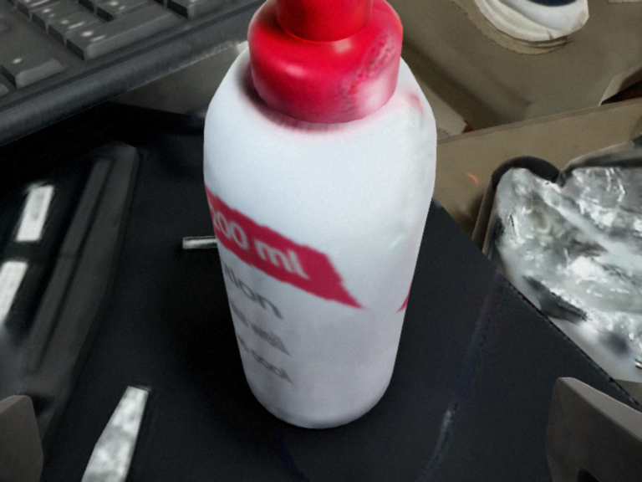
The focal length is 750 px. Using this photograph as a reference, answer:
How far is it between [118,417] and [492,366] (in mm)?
116

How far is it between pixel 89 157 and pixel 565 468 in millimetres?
208

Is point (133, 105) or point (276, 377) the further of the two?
point (133, 105)

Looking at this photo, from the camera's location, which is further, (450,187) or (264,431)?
(450,187)

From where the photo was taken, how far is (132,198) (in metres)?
0.27

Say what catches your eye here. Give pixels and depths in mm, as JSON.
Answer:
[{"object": "metal screw", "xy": [195, 243], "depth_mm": 256}, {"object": "white bottle", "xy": [338, 315], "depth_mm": 162}]

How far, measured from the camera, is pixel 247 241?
0.475 ft

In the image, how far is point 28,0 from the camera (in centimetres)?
27.6

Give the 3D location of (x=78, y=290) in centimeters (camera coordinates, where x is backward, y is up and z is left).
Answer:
(-23.9, -1.6, 7.8)

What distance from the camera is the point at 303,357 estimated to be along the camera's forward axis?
18.0 cm

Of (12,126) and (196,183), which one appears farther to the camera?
(196,183)

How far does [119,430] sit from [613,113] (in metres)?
0.67

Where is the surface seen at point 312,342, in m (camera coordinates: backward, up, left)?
(-0.172, -0.023, 0.002)

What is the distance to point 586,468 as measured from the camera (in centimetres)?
10.4

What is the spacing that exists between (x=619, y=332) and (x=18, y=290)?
0.48 meters

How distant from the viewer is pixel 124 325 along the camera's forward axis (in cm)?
24.4

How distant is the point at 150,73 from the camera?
0.778 feet

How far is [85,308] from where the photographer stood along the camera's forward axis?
0.776 ft
